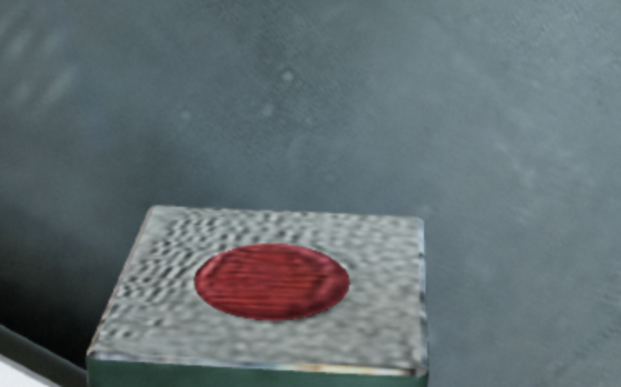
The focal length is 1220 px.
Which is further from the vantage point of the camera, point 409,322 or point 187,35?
point 187,35

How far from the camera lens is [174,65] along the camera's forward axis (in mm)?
243

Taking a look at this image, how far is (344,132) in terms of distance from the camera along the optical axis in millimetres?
247

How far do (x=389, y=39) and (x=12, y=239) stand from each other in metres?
0.091

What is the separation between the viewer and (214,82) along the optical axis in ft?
0.801

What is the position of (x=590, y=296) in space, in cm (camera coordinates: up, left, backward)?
(-2.2, -5.8, -25.9)

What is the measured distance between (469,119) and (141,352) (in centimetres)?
12.9

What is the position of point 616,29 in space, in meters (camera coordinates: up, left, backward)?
(0.031, -0.058, -0.237)

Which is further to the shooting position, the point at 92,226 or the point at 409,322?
the point at 92,226

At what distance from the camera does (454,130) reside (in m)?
0.246

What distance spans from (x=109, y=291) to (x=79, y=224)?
1.7 centimetres

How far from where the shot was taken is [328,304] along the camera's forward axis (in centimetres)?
13.9

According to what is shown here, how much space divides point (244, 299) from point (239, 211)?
2.3cm

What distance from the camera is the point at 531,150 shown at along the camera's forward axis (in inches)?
9.72

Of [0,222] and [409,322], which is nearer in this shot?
[409,322]

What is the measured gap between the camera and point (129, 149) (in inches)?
9.86

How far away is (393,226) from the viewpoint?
0.518 ft

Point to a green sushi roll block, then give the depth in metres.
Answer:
(326, 304), 0.139 metres
